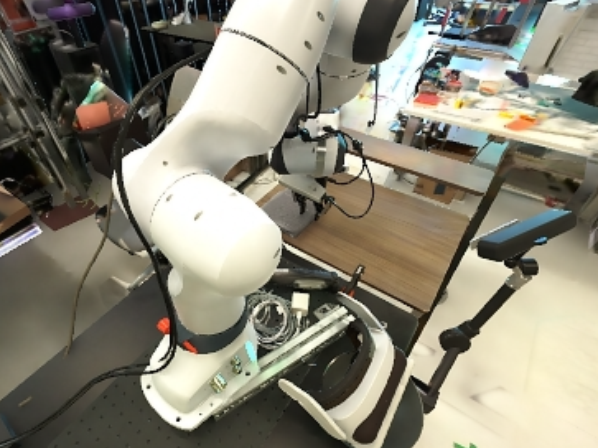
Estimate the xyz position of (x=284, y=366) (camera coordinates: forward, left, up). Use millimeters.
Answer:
(605, 33, -268)

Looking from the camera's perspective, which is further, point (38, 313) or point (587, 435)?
point (38, 313)

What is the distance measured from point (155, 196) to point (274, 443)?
485mm

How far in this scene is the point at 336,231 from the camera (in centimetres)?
106.5

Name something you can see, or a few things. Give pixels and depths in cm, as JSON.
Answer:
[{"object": "headset", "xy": [383, 387], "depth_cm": 53.9}, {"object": "black cylinder", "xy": [327, 282], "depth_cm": 75.9}]

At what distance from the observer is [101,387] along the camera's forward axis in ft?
1.960

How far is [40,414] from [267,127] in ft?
2.248

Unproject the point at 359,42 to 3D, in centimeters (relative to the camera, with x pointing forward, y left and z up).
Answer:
(39.8, -6.7, 21.3)

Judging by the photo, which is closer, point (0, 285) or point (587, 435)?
point (587, 435)

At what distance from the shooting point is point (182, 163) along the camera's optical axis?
0.353 metres

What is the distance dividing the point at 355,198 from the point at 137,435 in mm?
939

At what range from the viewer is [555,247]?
2088 mm

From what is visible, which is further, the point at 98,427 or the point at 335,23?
the point at 98,427

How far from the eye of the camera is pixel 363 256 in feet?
3.257

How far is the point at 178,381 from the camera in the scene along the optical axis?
1.587 feet

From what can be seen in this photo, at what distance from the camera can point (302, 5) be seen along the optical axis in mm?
315

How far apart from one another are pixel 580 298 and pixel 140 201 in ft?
7.229

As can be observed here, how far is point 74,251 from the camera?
184.3cm
